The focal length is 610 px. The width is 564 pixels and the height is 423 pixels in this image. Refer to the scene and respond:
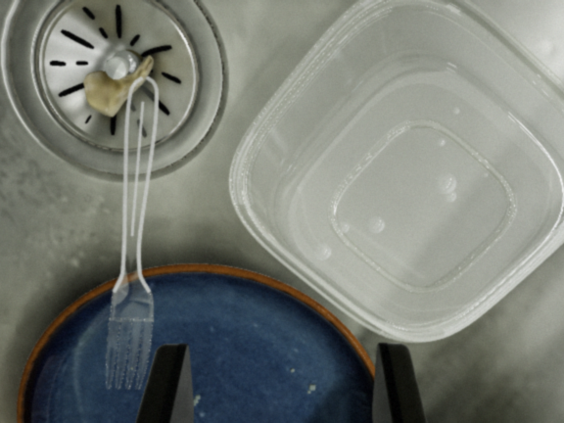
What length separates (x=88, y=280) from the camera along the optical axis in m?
0.367

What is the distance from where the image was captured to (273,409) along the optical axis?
37.7cm

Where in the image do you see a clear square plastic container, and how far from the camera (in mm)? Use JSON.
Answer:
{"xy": [405, 121], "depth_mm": 263}

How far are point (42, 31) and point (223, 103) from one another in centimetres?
10.1

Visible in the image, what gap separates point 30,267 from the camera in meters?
0.364

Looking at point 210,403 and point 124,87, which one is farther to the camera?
point 210,403

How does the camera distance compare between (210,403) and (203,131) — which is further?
(210,403)

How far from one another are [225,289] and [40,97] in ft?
0.479

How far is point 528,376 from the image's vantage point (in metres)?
0.328

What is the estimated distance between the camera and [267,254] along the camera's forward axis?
35.7cm

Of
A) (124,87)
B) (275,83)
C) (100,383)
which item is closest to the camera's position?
(275,83)

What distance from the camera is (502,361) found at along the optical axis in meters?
0.346

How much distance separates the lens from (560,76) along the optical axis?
1.004 ft

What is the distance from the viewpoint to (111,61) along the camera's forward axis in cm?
33.2

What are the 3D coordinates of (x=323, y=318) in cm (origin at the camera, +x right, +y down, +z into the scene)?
(2.3, 5.9, 34.1)

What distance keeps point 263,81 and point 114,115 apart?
0.089m

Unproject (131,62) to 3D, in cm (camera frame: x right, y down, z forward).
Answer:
(-8.5, -8.4, 34.8)

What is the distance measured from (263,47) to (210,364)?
186 millimetres

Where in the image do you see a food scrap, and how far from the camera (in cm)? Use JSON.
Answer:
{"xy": [109, 92], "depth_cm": 34.8}

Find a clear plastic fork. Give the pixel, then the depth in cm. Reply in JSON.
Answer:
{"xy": [129, 312], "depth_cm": 32.8}
